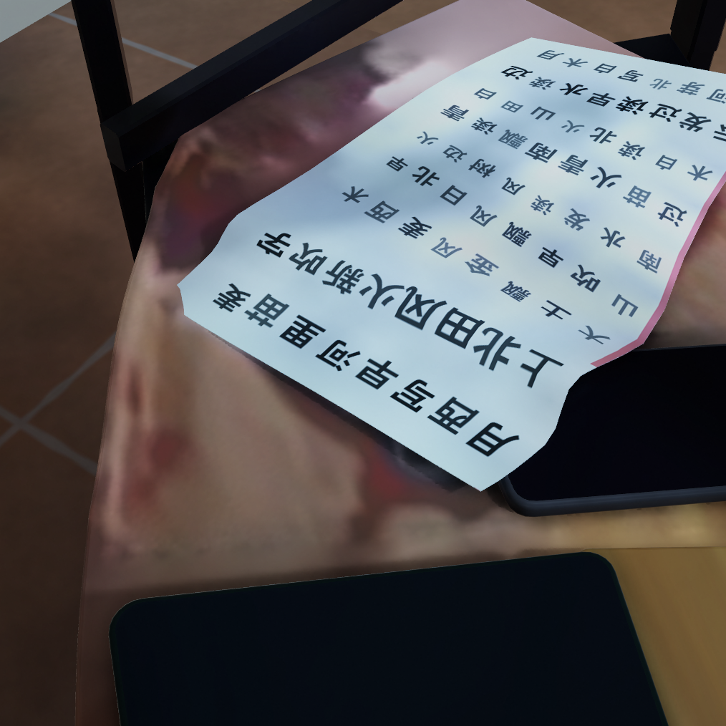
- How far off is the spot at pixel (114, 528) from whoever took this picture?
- about 14.5 inches
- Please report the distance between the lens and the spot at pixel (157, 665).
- about 11.9 inches
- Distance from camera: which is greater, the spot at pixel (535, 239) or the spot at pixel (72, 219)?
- the spot at pixel (72, 219)
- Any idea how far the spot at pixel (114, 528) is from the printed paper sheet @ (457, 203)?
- about 9.0 inches
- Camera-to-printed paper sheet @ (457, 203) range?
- about 19.1 inches
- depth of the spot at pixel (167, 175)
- about 20.2 inches
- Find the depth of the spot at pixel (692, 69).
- about 22.8 inches
